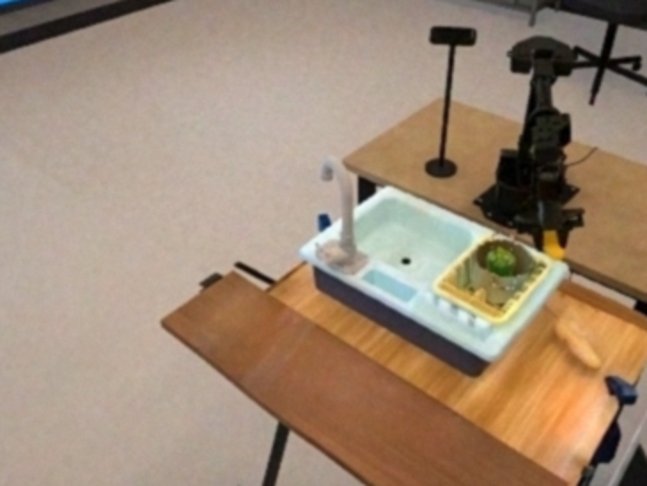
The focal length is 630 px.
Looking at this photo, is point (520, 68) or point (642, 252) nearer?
point (520, 68)

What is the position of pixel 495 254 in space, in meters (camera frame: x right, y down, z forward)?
(0.287, 0.019, 1.033)

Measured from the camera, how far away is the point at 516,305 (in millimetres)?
948

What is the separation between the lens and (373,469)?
761 mm

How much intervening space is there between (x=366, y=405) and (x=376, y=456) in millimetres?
78

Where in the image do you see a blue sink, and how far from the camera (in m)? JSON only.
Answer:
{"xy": [392, 235], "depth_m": 1.202}

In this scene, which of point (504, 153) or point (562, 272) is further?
point (504, 153)

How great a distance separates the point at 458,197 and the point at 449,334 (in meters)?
0.521

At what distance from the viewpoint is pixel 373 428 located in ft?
2.643

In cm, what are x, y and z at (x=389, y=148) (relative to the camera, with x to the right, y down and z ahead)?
(16.2, -23.5, 154.8)

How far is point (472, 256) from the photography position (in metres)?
1.063

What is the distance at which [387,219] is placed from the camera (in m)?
1.224

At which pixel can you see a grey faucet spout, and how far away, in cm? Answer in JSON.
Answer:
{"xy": [334, 254], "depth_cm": 101.2}

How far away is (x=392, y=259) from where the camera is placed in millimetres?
1148

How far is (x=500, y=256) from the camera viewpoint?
102.6 centimetres

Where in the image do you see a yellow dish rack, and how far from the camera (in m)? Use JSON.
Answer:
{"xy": [488, 311], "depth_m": 0.960}

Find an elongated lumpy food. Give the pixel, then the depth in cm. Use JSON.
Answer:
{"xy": [585, 352], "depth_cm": 95.0}

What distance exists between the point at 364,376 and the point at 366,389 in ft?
0.070

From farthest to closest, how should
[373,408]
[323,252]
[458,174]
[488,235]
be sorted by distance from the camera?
1. [458,174]
2. [488,235]
3. [323,252]
4. [373,408]

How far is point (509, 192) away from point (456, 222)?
0.211m

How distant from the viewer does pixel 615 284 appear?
1156 millimetres
